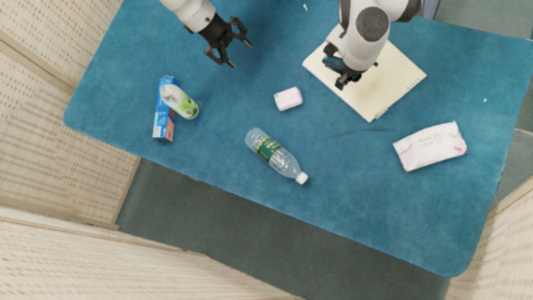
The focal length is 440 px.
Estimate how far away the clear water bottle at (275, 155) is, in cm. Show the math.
Actual span ≈ 19.7 cm
Endpoints: (248, 132), (298, 174)
Span in pixels = sqrt((298 - 248)^2 + (174 - 132)^2) = 65 px
Depth = focal length * actual span / span in pixels = 440 * 19.7 / 65 = 133.4 cm
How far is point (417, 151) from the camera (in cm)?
118.6
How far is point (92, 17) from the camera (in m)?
1.772
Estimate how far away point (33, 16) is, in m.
1.512
